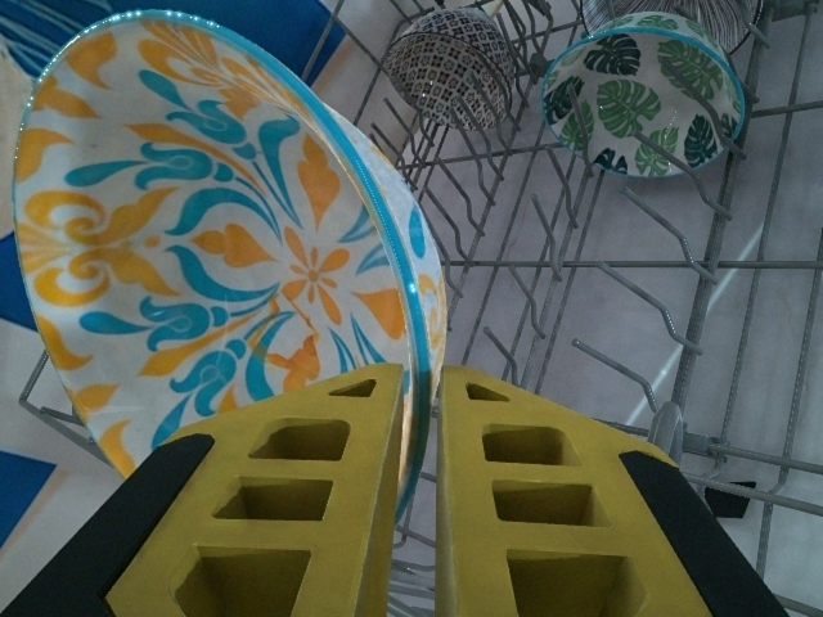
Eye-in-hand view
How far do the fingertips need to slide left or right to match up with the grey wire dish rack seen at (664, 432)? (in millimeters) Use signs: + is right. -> +52
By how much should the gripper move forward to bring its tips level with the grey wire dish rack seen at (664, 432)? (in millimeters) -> 13
